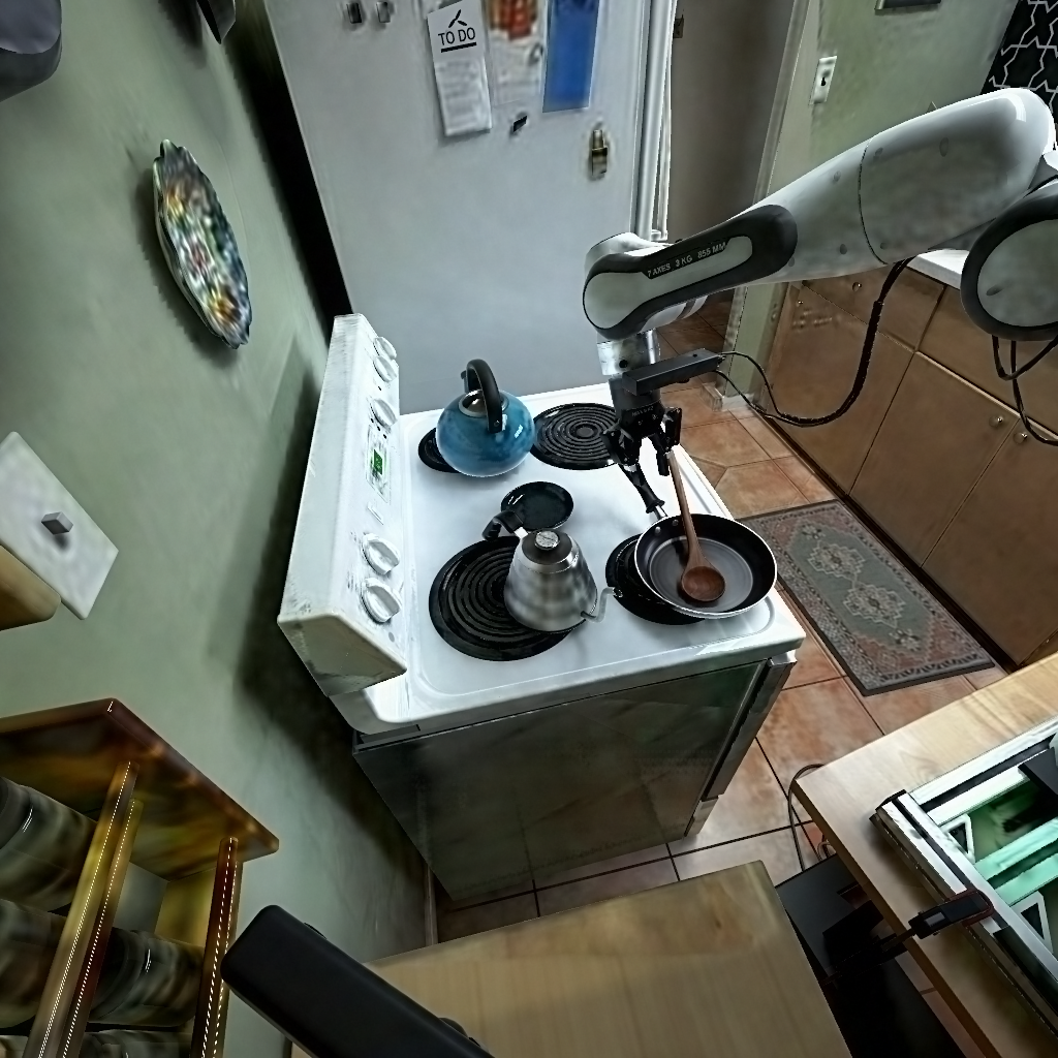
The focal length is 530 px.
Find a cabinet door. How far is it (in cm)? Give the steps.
Location: (900, 495)
Edge pixels: (877, 524), (969, 383)
Size in pixels = sqrt((969 - 877)^2 + (524 - 383)^2) = 168 px
True size: about 60.6 cm
Depth = focal length * true size / size in pixels = 530 * 60.6 / 168 = 191.2 cm
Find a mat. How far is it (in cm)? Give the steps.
Location: (897, 647)
Edge pixels: (771, 511), (930, 681)
Size in pixels = sqrt((930 - 771)^2 + (681 - 511)^2) = 233 px
True size: about 80.0 cm
Depth = focal length * true size / size in pixels = 530 * 80.0 / 233 = 182.0 cm
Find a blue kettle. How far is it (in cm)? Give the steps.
Location: (491, 445)
Edge pixels: (443, 458), (512, 395)
Size in pixels = sqrt((512 - 443)^2 + (458 - 395)^2) = 93 px
True size: about 18.4 cm
Depth = focal length * true size / size in pixels = 530 * 18.4 / 93 = 104.9 cm
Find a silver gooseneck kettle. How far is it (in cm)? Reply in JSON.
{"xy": [569, 586], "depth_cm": 73.2}
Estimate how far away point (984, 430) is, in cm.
155.6
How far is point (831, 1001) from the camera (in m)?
1.125
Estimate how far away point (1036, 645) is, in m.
1.522
